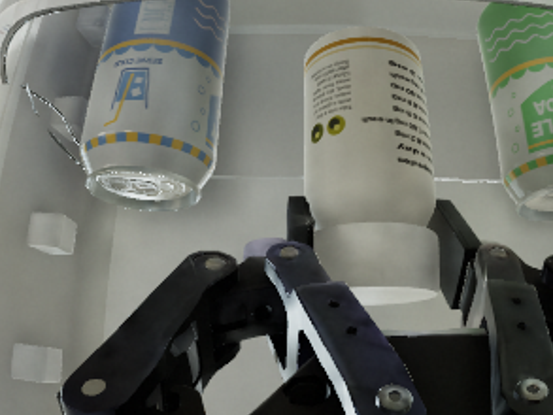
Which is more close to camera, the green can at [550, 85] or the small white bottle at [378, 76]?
the small white bottle
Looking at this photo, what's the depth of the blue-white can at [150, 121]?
20.3cm
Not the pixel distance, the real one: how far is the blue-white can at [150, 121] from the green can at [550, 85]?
18.5cm
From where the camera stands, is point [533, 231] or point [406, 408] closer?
point [406, 408]
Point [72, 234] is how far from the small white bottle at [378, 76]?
15.8cm
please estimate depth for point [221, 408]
23.4cm
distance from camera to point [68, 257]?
24.5cm
